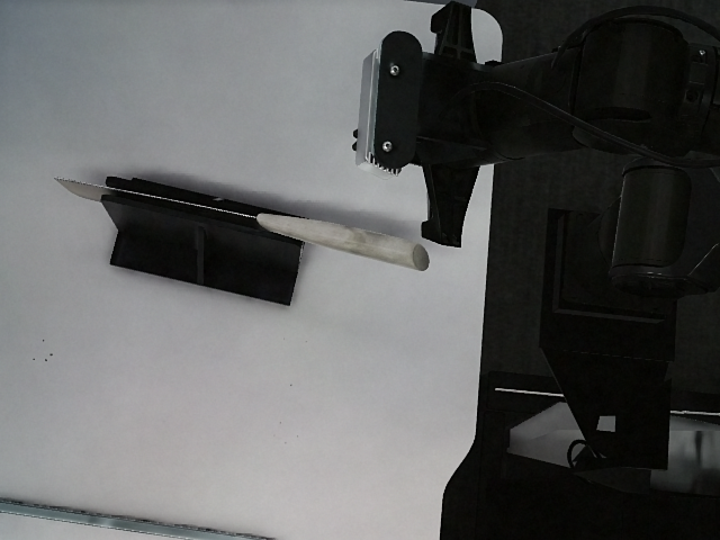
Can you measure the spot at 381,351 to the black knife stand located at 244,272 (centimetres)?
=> about 13.6 centimetres
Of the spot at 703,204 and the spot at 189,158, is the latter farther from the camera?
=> yes
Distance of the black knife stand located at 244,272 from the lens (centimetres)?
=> about 99.6 centimetres
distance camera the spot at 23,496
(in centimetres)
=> about 95.6 centimetres
